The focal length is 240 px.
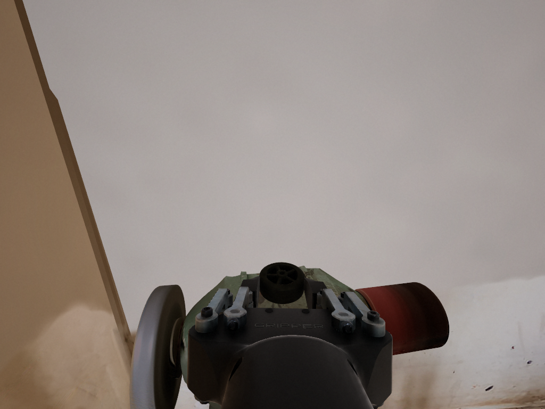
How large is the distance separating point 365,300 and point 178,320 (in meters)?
0.225

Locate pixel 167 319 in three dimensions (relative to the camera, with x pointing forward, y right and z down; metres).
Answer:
(0.253, -0.112, 0.123)

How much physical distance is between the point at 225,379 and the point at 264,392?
36 millimetres

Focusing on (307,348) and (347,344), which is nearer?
(307,348)

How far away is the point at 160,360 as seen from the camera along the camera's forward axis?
22.7 centimetres

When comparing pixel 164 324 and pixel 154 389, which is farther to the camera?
pixel 164 324

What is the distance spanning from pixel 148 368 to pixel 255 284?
0.131m

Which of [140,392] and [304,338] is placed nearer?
[304,338]

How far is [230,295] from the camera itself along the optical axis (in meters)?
0.152

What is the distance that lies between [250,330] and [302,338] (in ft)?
0.120

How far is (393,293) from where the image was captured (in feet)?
0.975

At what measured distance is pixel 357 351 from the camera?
0.314 ft

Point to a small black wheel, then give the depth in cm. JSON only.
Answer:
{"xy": [287, 281], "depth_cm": 21.0}

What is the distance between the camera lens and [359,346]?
3.87 inches

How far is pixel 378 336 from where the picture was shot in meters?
0.104

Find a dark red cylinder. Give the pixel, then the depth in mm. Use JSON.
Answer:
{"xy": [405, 311], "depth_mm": 278}

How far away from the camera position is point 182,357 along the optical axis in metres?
0.240

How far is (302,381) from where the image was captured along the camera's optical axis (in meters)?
0.061

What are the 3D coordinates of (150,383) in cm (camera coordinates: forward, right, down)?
(20.6, -10.6, 15.6)
